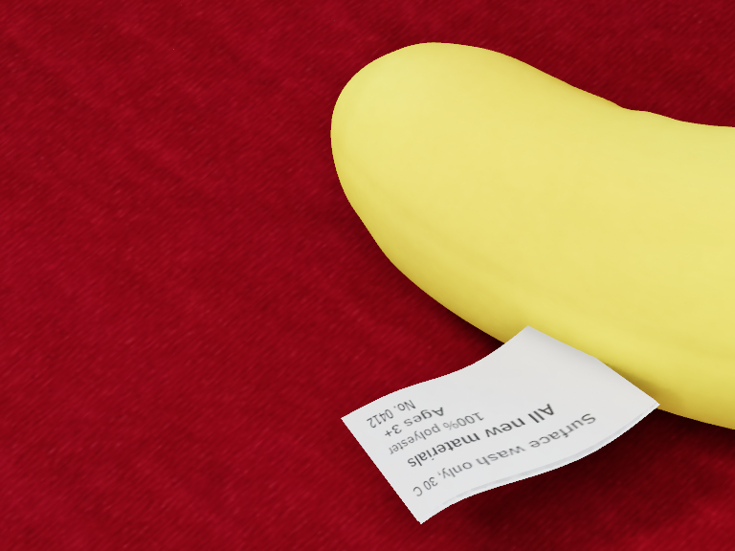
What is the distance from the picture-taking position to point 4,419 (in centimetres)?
53.6

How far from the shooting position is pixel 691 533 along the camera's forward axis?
51.0 cm

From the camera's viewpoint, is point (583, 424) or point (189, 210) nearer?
point (583, 424)

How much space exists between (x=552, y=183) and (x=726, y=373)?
0.041 metres

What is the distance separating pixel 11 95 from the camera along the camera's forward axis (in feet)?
1.911

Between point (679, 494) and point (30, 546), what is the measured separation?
0.352 feet

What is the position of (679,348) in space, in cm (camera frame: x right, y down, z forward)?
(4.9, 1.1, 49.4)

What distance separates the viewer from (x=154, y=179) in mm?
567

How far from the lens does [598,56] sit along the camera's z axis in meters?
0.576

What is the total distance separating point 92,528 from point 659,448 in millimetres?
95

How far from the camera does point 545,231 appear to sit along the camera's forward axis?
500 mm

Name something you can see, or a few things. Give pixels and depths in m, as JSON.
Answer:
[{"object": "yellow plush banana", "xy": [482, 146], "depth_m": 0.506}]

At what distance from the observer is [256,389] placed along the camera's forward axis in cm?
53.6

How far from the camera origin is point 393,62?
52.4 centimetres

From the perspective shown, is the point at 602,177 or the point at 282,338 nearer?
the point at 602,177

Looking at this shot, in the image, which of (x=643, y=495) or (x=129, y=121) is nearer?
(x=643, y=495)

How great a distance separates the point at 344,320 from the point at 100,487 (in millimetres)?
52

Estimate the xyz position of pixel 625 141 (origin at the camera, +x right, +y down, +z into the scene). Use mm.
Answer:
(41, -21, 502)
